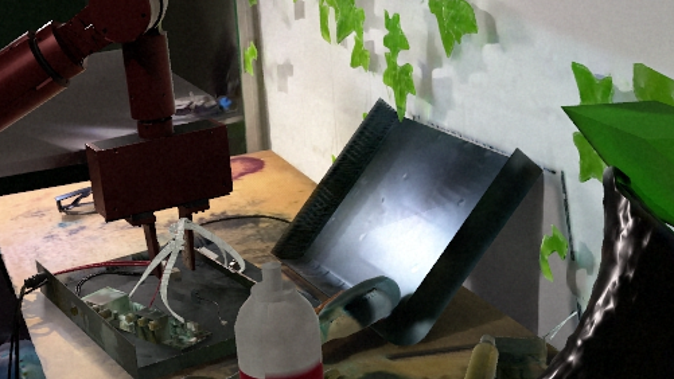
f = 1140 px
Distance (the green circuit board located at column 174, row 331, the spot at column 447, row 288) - 262 millimeters.
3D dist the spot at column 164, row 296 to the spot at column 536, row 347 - 358 millimeters.
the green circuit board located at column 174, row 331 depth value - 1083 millimeters.
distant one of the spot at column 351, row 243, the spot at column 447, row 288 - The spot at column 351, row 243.
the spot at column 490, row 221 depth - 1049 millimeters.
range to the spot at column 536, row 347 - 985 millimeters.
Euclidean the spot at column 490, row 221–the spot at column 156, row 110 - 352 millimeters.
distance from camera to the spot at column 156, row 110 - 1144 millimeters.
